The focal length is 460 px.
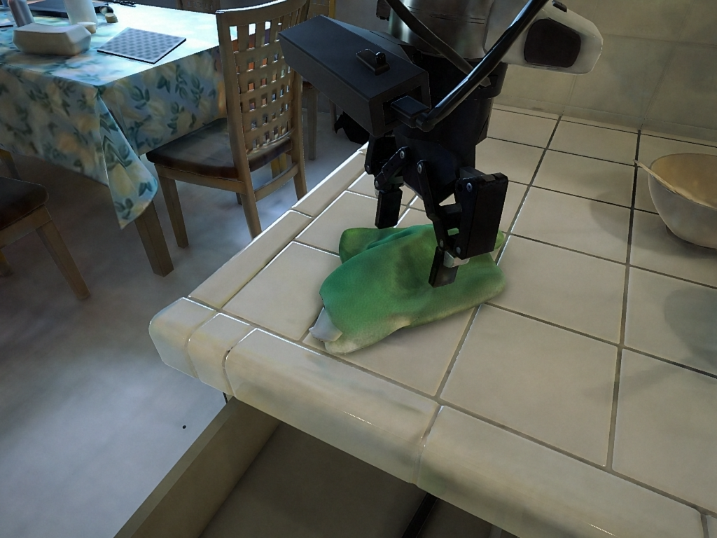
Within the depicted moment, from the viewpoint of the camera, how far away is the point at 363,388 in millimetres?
325

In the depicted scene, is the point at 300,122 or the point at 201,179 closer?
the point at 201,179

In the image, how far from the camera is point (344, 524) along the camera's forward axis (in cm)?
43.0

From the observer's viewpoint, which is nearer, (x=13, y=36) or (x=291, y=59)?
(x=291, y=59)

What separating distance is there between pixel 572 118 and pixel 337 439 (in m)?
0.62

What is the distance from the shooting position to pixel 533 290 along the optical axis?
40.8 cm

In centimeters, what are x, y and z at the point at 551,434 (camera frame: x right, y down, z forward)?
(12.6, 10.8, 30.1)

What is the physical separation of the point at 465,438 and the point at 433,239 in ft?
0.60

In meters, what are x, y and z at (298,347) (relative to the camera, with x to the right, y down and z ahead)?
(-0.046, 0.060, 0.355)

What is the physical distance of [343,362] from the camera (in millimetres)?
347

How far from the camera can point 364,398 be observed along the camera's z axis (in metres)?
0.32

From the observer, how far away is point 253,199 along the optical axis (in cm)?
166.7

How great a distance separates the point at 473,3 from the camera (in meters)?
0.25

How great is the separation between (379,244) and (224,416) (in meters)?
0.21

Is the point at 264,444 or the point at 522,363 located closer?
the point at 522,363

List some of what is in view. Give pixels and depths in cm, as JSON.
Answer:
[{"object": "chequered board", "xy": [156, 50], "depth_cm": 159.6}, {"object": "dining chair", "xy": [225, 156], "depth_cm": 166.1}, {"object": "off-white box", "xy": [72, 43], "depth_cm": 153.5}]

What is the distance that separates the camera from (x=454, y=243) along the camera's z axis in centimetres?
33.8

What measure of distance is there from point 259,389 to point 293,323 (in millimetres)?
59
